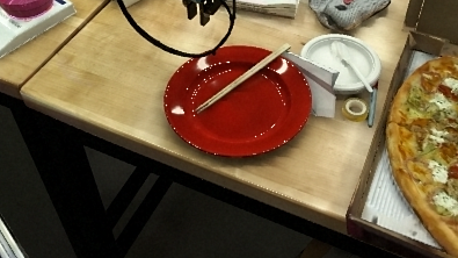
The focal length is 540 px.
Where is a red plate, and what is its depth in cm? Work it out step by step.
Location: (241, 116)
Opposite edges: (163, 101), (311, 101)
Span in pixels = 311 - 163 = 148 px
Physical span ≈ 25.8 cm
Distance from the camera = focal length · physical span / span in pixels = 540 · 25.8 / 148 = 94.1 cm
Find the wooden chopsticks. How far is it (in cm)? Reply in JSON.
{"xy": [278, 54], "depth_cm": 102.4}
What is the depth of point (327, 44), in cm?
106.9
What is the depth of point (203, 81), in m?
1.002
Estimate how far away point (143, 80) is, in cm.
100.7
